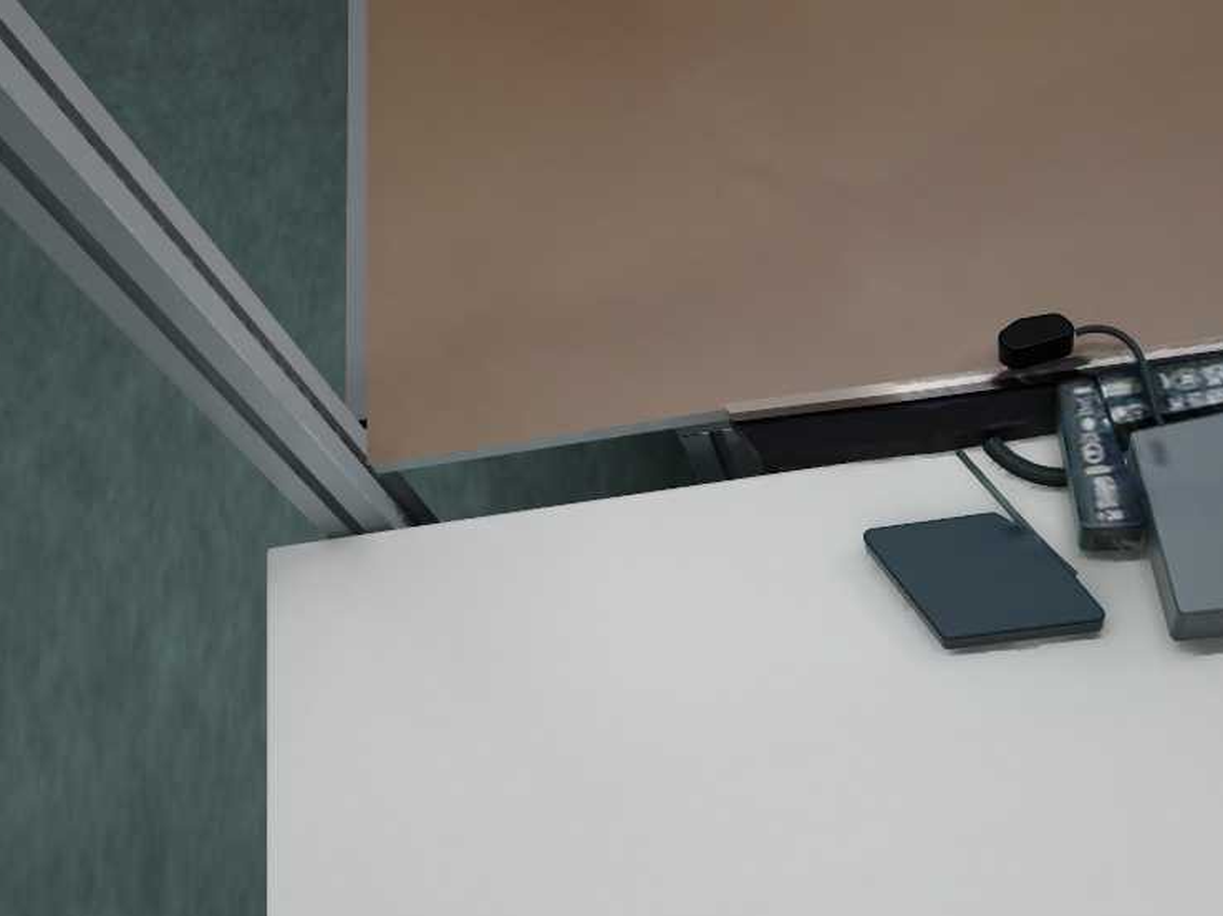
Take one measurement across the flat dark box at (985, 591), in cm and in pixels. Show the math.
True span ~ 6.5 cm
Opposite edges: (976, 513), (992, 644)
Span in pixels = sqrt((992 - 976)**2 + (644 - 513)**2) = 132 px
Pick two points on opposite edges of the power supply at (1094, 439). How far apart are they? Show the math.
True span ~ 8.6 cm
Opposite edges: (1083, 377), (1115, 551)
Span in pixels = sqrt((1115 - 1083)**2 + (551 - 377)**2) = 177 px
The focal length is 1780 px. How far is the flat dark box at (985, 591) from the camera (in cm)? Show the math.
Distance = focal length * true span / span in pixels = 1780 * 6.5 / 132 = 87.7 cm
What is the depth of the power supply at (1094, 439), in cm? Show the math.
Distance = focal length * true span / span in pixels = 1780 * 8.6 / 177 = 86.5 cm
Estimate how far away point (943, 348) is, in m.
0.889
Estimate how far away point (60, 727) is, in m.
1.798
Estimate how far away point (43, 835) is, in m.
1.764
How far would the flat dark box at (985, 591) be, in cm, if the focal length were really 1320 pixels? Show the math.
Distance = focal length * true span / span in pixels = 1320 * 6.5 / 132 = 65.0 cm
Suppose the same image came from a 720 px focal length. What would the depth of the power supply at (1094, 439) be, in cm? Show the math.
Distance = focal length * true span / span in pixels = 720 * 8.6 / 177 = 35.0 cm
